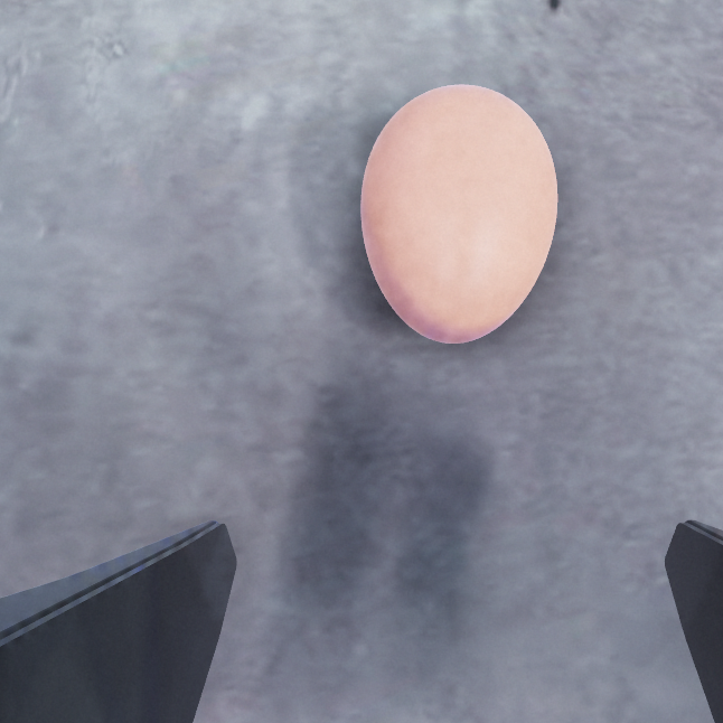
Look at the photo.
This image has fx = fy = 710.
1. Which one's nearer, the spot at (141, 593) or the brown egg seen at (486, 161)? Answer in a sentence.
Of the spot at (141, 593) and the brown egg seen at (486, 161), the shallower in depth is the spot at (141, 593).
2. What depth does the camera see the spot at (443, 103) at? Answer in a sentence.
Along the camera's viewing axis, the spot at (443, 103) is 14.2 cm out.
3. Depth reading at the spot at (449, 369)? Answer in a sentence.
The depth at the spot at (449, 369) is 17.0 cm.
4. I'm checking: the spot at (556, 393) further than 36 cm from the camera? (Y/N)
N
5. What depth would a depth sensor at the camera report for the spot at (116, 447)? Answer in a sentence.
Relative to the camera, the spot at (116, 447) sits at a depth of 17.2 cm.
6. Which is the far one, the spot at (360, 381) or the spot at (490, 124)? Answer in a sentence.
From the camera's viewpoint, the farther of the spot at (360, 381) and the spot at (490, 124) is the spot at (360, 381).
